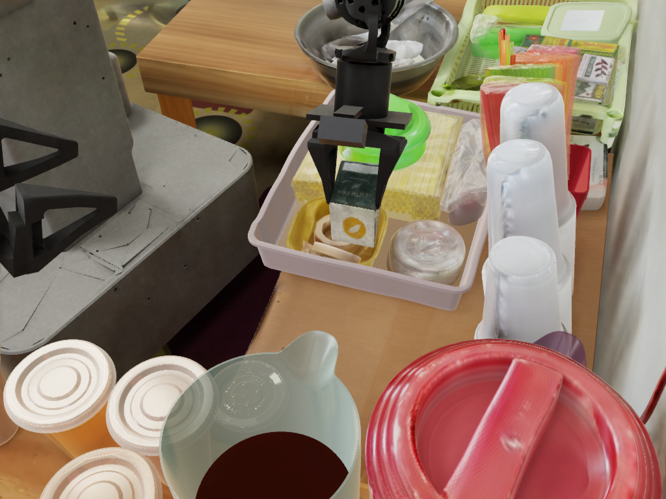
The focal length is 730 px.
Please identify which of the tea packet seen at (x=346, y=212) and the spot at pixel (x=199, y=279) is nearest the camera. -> The tea packet seen at (x=346, y=212)
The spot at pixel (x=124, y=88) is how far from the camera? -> 126.2cm
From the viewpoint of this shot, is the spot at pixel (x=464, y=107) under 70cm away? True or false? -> False
